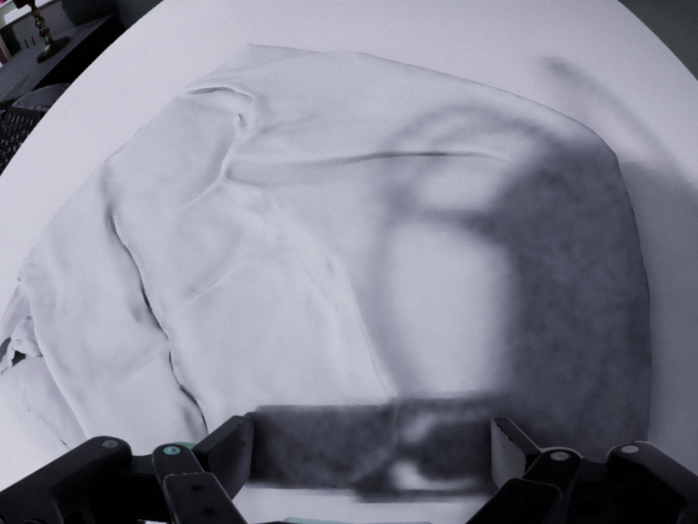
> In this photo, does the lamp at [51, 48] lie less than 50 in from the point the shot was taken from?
yes
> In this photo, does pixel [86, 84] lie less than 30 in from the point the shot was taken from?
yes
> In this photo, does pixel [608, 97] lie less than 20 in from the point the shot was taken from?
yes
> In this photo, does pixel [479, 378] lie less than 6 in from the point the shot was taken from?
yes
